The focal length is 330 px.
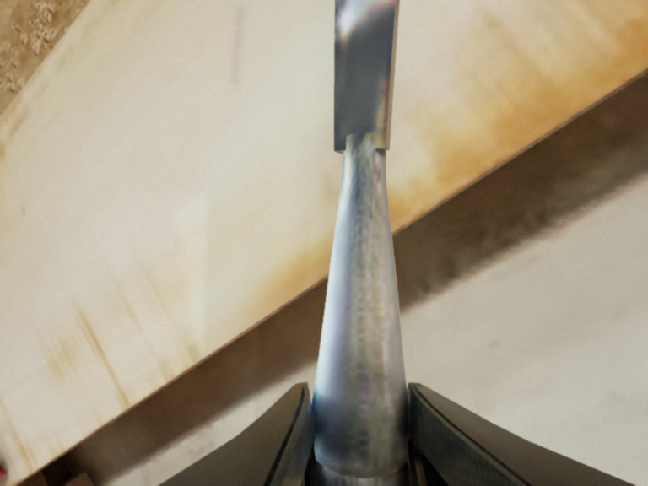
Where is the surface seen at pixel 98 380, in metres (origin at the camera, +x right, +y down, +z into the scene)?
(-0.127, 0.078, 0.186)

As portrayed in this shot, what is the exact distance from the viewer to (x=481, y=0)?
119mm

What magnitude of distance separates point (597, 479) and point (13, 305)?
0.925 feet

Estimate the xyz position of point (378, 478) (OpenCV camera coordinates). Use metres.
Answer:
(0.011, 0.047, 0.066)

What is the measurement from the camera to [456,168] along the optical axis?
124mm

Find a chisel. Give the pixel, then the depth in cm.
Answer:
(357, 286), 7.0 cm

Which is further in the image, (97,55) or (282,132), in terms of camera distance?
(97,55)

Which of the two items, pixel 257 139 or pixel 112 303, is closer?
pixel 257 139

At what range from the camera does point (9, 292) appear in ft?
0.680

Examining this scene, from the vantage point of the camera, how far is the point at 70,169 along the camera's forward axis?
186 millimetres

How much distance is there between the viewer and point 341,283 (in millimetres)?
72

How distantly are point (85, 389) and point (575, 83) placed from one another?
272mm

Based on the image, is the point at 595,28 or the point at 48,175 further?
the point at 48,175

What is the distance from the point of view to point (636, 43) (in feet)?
0.348

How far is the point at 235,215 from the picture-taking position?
0.154m

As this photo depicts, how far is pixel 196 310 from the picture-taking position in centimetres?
16.3

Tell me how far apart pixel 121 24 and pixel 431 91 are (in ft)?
0.532

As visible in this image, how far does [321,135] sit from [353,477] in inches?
4.66
